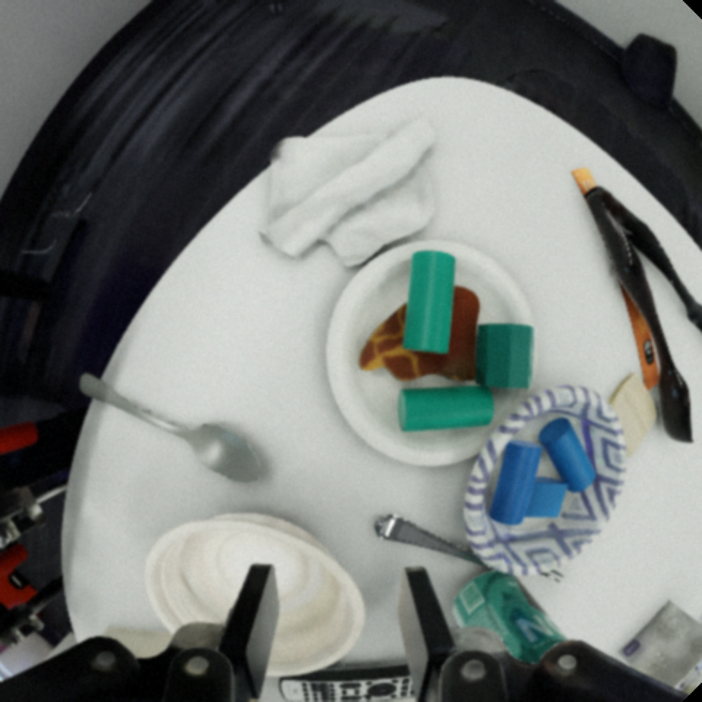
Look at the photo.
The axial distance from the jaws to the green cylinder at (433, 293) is 0.102 meters.
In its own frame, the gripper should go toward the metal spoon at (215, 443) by 0.089 meters left and 0.005 meters up.
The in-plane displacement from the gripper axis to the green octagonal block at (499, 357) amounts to 0.100 meters right and 0.068 meters up.
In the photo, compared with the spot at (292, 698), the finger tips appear higher.
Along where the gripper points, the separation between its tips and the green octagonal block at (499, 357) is 0.109 meters.
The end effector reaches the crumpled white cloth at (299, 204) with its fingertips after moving 0.028 meters left, 0.177 meters up and 0.139 meters forward.
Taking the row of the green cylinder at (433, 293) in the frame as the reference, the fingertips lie below it.
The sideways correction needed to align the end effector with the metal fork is 0.038 meters right.
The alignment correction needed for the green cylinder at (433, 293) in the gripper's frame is 0.055 meters right and 0.106 meters up.
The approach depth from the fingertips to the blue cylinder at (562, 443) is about 0.117 meters.
